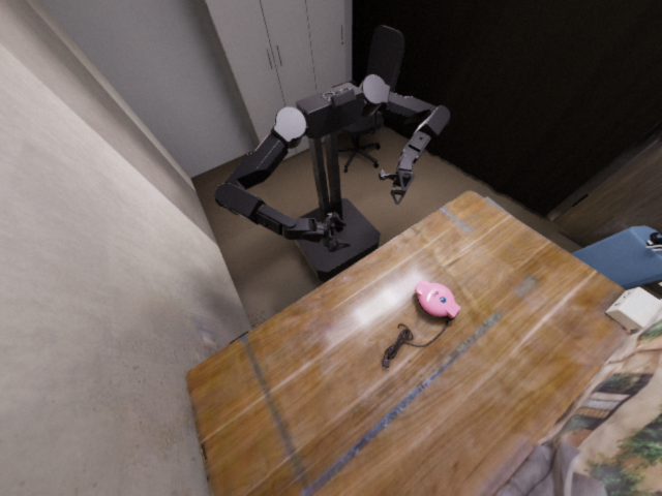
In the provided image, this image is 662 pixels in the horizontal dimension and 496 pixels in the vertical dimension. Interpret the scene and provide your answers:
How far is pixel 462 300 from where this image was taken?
0.801 meters

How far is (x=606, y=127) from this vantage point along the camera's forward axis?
1379 millimetres

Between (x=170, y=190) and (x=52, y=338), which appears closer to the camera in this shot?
(x=52, y=338)

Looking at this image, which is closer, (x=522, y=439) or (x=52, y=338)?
(x=52, y=338)

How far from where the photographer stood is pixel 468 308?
784mm

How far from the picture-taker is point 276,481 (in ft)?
1.921

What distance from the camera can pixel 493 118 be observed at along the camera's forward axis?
185.2 cm

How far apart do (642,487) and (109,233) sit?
1.473m

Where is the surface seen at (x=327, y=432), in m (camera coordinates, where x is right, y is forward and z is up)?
(-0.011, 0.631, -0.550)

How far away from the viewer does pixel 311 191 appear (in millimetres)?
2418

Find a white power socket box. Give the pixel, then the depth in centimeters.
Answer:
[631,307], 69.9 centimeters

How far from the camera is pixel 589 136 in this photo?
146.6cm

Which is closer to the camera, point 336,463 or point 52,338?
point 52,338

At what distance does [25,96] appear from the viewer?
2.589 ft

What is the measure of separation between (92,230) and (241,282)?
1.215 metres

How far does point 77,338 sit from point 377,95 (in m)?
1.235

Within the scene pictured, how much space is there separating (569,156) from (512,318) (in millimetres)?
1711

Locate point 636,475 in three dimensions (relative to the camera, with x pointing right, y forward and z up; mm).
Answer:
(517, 358, -386)

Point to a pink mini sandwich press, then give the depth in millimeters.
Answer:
(429,297), 745 millimeters
